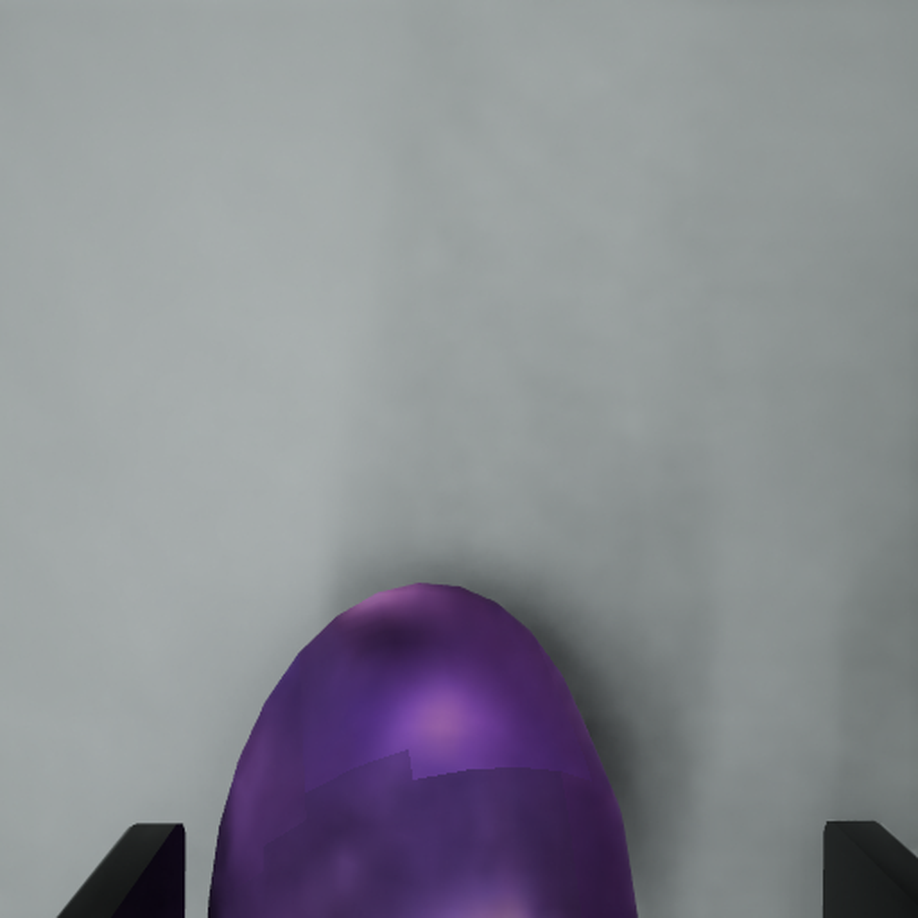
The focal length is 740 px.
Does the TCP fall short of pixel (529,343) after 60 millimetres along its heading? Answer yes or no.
no
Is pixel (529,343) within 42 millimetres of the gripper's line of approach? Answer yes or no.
no
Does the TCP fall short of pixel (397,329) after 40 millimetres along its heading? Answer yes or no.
no
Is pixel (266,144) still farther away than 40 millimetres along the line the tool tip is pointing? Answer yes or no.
no
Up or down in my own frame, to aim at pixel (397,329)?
up
